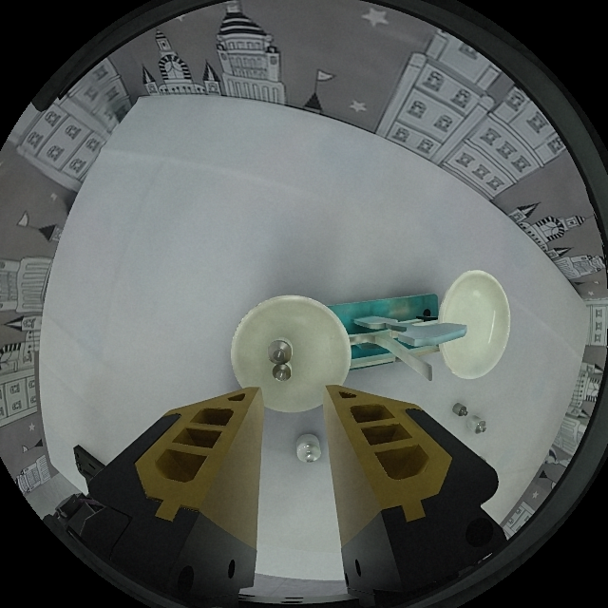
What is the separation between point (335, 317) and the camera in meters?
0.133

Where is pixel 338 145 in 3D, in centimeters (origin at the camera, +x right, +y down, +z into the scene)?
(3.9, -17.9, 22.1)

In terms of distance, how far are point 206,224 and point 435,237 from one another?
9.64 inches

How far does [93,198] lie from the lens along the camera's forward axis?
20.7cm

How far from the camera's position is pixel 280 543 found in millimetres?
212

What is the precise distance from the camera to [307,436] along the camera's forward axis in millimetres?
209

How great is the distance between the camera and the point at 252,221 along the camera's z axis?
216 millimetres

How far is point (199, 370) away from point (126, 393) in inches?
4.41

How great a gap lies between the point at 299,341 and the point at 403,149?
0.258 m

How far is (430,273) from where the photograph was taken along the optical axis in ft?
0.733

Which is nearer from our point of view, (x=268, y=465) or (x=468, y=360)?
(x=468, y=360)

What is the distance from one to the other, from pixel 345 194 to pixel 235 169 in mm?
121

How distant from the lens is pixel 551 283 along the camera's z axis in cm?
23.5

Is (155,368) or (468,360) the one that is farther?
(155,368)

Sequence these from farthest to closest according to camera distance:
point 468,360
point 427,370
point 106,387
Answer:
point 106,387 > point 468,360 > point 427,370

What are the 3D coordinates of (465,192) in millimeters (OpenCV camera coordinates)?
(209, -144, 228)

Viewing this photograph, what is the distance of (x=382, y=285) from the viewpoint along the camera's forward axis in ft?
0.725
